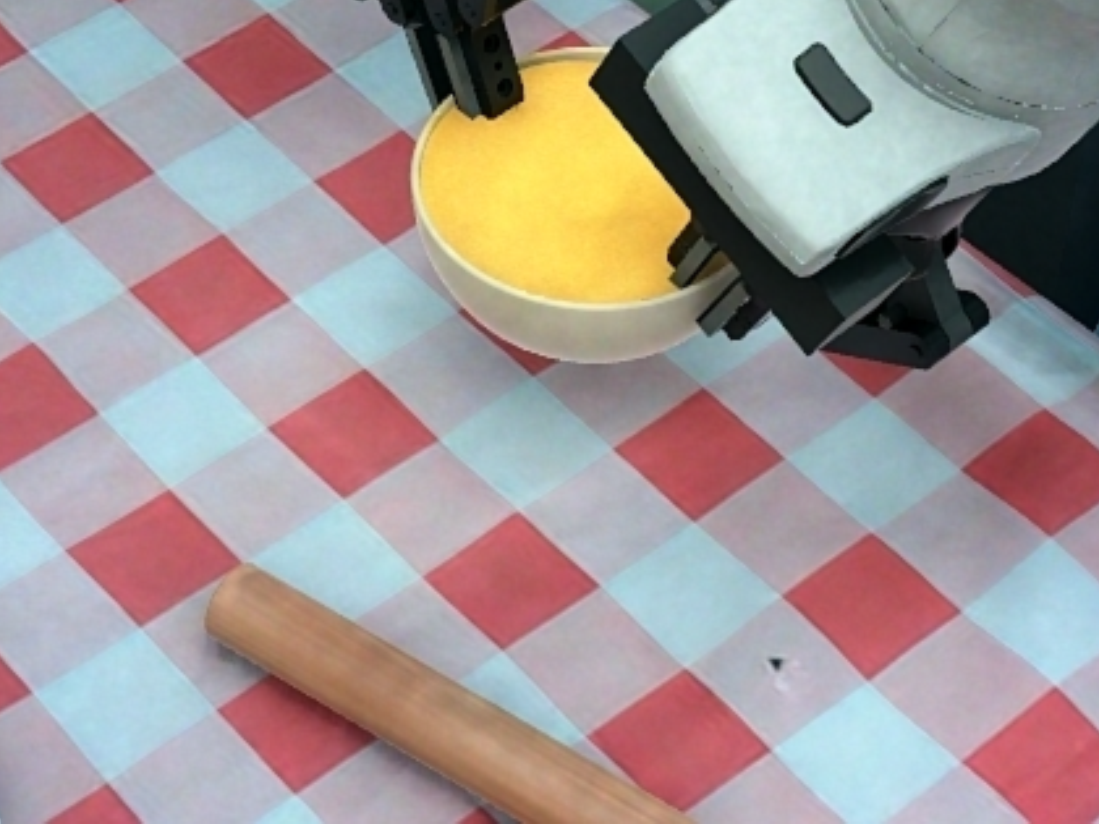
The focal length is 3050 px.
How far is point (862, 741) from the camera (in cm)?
92.1
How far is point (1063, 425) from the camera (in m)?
1.001
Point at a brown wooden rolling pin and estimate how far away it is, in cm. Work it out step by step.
Location: (404, 681)
Edges: (423, 763), (467, 688)
Apparent span = √((467 - 423)² + (763 - 688)²) = 87 px
True span ≈ 2.6 cm
Depth = focal length · true span / apparent span = 3050 · 2.6 / 87 = 91.1 cm
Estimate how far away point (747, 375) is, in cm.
101.7
